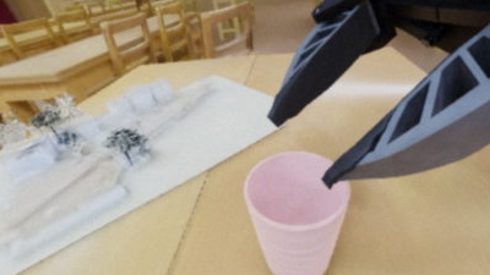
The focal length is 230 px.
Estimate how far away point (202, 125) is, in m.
0.467
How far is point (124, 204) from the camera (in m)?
0.315
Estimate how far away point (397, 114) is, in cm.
8.0
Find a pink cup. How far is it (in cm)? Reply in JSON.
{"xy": [289, 246], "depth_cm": 16.4}
